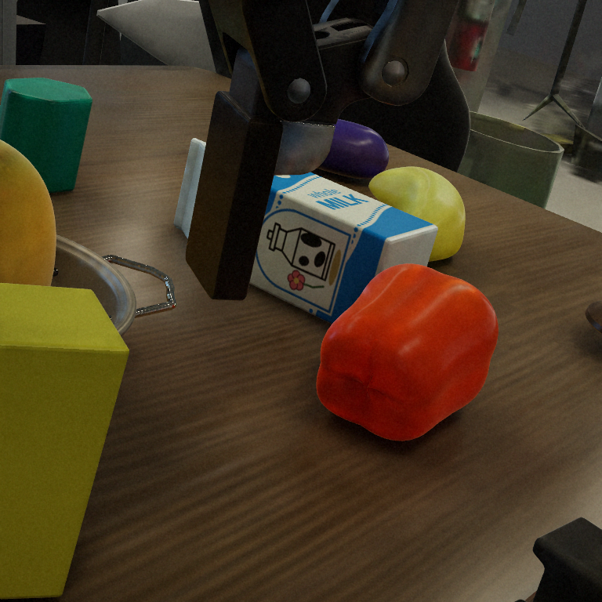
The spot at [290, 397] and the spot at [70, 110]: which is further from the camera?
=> spot at [70, 110]
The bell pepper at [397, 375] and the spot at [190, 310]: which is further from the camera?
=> spot at [190, 310]
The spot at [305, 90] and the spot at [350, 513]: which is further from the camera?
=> spot at [350, 513]
